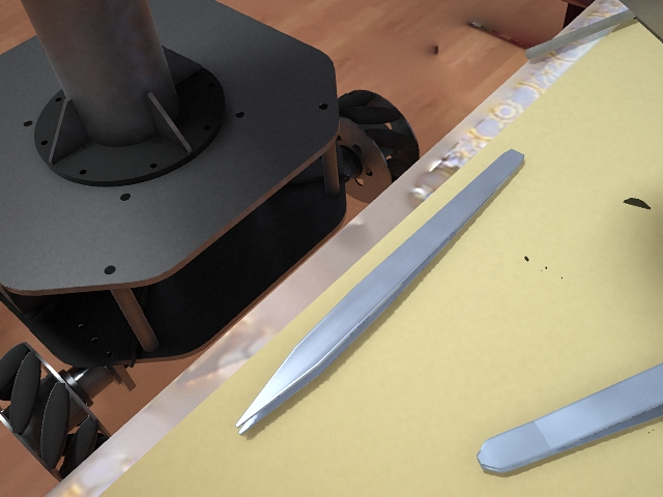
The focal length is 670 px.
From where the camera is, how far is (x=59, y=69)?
2.525 ft

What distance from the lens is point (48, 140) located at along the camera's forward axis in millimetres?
863

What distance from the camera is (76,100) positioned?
31.52 inches

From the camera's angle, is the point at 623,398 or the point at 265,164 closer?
the point at 623,398

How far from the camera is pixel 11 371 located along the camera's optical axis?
2.682ft

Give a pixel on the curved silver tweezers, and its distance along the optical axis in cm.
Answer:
[566, 435], 19.3 cm

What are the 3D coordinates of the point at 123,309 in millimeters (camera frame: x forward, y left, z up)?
(773, 238, -69)

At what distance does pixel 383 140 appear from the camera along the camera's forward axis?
3.425 ft

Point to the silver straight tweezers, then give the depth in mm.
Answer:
(466, 205), 251 mm

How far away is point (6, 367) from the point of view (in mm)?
816

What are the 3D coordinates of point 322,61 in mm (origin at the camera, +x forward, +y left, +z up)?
(941, 12, 261)

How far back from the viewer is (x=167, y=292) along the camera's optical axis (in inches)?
35.61

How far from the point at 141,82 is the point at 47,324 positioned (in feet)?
1.13

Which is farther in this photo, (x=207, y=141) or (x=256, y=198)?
(x=207, y=141)

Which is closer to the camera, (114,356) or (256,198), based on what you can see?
(256,198)

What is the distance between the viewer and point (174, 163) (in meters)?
0.82

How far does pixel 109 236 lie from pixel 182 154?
5.43 inches

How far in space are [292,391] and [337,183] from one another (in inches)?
30.82

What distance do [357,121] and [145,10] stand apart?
0.39m
